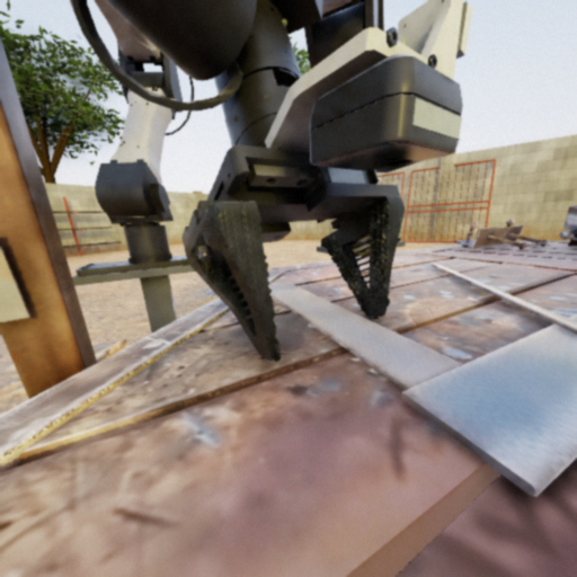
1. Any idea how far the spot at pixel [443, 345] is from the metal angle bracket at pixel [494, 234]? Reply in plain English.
The estimated distance from the metal angle bracket at pixel [494, 234] to the spot at pixel [443, 345] is 0.538 m.
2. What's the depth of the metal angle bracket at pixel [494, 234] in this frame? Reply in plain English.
The metal angle bracket at pixel [494, 234] has a depth from the camera of 0.520 m.
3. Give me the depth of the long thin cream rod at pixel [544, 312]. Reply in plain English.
The depth of the long thin cream rod at pixel [544, 312] is 0.158 m.
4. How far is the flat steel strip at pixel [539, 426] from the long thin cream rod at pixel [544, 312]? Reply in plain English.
Taking depth into account, the flat steel strip at pixel [539, 426] and the long thin cream rod at pixel [544, 312] are 0.120 m apart.
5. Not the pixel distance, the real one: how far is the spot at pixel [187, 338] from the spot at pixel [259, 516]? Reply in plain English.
A straight line from the spot at pixel [187, 338] to the spot at pixel [259, 516] would be 0.124 m long.
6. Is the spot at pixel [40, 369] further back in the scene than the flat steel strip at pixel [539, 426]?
yes
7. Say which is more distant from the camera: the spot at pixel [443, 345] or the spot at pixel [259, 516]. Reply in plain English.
As for the spot at pixel [443, 345] and the spot at pixel [259, 516], the farther away is the spot at pixel [443, 345].
